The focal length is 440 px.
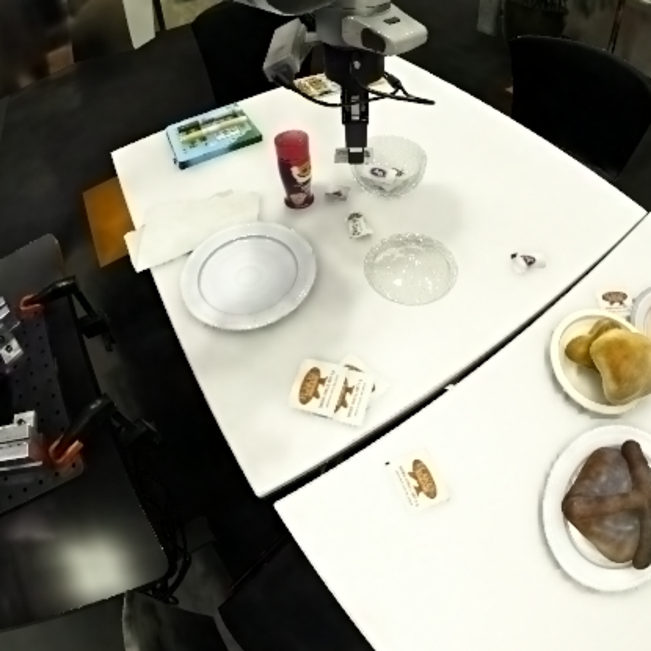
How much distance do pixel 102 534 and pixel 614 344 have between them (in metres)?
0.581

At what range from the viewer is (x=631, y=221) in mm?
596

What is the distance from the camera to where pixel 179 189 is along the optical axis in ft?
2.324

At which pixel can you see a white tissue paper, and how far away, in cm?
(212, 214), 65.9 cm

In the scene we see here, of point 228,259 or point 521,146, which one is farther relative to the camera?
point 521,146

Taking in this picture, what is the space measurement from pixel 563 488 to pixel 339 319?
33.0 cm

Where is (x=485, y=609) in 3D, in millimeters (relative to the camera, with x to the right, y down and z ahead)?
(148, 281, 346)

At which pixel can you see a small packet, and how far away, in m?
[312, 396], 0.481 m

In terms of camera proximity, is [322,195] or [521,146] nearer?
[322,195]

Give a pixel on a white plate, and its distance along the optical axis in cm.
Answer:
(243, 280), 58.4 cm

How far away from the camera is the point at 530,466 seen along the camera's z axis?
419mm

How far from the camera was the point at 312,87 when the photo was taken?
2.865 feet

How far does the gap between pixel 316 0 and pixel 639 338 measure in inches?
19.24

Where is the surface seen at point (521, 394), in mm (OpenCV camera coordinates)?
(222, 86, 466)

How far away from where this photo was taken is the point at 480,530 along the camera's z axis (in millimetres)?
390

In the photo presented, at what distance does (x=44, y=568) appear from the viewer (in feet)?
1.210

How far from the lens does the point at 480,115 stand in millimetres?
787

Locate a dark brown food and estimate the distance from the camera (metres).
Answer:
[621,483], 0.358 metres

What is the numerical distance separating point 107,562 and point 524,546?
42.1 cm

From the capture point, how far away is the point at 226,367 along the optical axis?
0.514 metres

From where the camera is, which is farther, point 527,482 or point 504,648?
point 527,482
